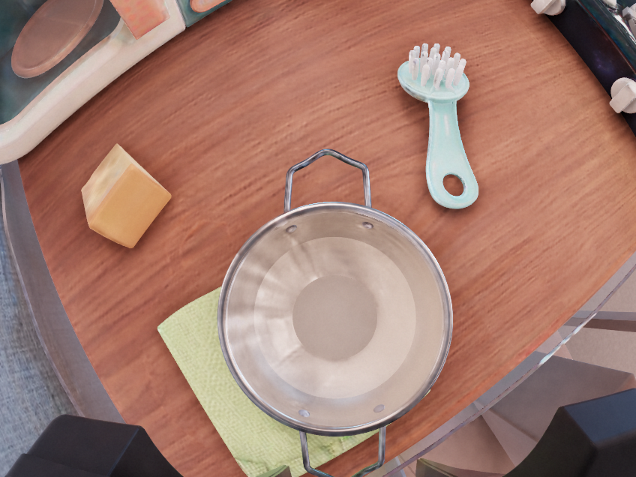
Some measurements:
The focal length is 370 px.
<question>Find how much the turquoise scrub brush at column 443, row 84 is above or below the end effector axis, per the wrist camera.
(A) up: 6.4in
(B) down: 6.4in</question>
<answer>A</answer>
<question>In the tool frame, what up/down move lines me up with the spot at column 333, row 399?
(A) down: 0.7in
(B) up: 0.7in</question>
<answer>B</answer>
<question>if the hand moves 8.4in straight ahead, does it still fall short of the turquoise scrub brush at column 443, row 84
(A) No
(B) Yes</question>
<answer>A</answer>
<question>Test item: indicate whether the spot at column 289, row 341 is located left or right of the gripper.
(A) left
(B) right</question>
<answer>A</answer>
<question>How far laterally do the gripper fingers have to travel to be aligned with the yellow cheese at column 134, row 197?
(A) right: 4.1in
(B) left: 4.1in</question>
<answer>B</answer>
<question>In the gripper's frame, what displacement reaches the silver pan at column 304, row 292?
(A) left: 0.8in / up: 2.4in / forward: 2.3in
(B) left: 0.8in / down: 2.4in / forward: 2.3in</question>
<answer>A</answer>
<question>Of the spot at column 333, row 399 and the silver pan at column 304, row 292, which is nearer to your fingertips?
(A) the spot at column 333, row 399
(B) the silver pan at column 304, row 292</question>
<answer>A</answer>
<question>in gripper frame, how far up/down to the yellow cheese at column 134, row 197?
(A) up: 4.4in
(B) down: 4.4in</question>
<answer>A</answer>
